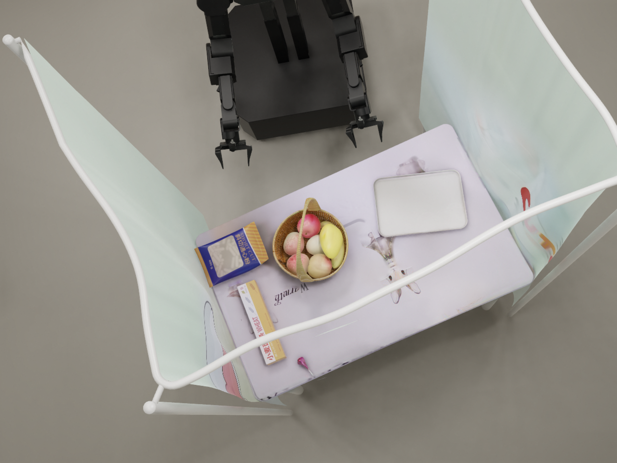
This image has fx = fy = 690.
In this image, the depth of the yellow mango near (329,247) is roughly 7.4 ft.
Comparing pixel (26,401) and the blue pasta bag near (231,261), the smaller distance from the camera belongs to the blue pasta bag near (231,261).
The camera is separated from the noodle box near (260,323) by 7.5 ft.
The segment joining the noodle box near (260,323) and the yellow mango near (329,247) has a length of 1.1 ft.
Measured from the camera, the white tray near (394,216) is 7.8 ft away.
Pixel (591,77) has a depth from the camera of 10.5 ft.
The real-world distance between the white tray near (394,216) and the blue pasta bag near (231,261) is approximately 1.9 ft.
